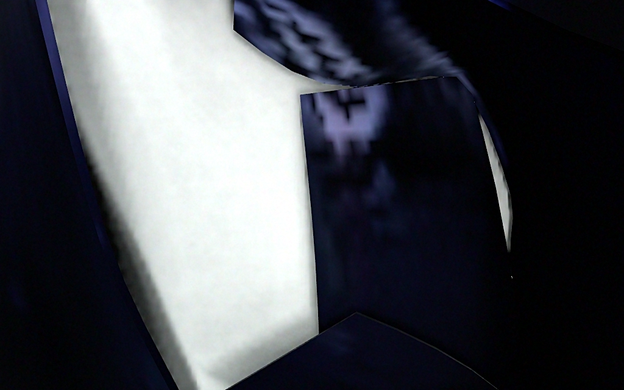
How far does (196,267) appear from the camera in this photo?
0.15 meters

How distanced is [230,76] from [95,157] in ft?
0.11

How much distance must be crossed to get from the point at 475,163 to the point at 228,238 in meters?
0.05

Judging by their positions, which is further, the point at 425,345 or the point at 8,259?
the point at 425,345

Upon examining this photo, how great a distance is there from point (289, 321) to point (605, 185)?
0.228ft

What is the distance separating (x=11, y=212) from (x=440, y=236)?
0.08 metres

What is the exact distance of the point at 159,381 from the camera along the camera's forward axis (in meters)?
0.11

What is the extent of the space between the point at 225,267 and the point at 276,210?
0.02 m

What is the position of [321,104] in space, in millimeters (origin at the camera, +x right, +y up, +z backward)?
(2, 18, -140)

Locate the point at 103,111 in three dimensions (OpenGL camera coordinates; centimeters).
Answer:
(-4.2, 1.7, -14.5)

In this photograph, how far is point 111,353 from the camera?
11.4 centimetres

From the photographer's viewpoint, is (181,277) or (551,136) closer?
(551,136)

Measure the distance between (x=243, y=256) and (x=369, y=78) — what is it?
46mm

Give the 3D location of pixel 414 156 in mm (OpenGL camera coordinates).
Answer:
(20, 8, -141)

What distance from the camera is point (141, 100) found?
0.473 ft

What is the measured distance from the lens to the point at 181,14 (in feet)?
0.46

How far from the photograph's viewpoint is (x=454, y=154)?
5.54 inches

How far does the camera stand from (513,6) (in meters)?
0.07

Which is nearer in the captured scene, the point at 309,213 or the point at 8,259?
the point at 8,259

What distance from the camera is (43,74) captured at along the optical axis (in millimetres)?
99

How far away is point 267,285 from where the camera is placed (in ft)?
0.50
